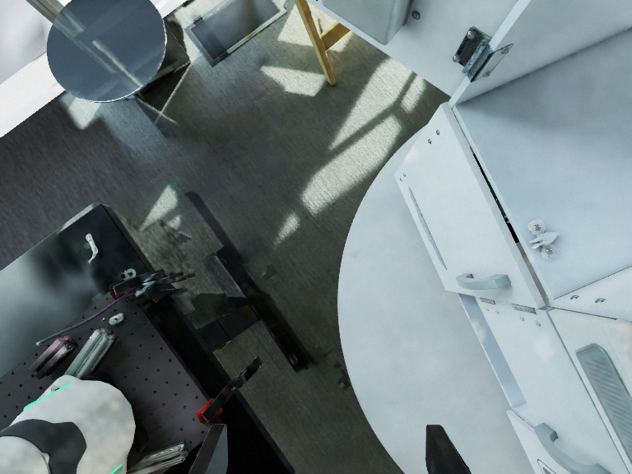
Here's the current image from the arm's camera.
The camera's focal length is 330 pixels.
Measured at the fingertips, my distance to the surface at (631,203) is 40.9 cm.
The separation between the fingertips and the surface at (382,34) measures 33.2 cm.
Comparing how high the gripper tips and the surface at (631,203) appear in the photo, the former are lower.
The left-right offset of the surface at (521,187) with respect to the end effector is 22.1 cm to the right.
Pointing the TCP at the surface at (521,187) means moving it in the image up.
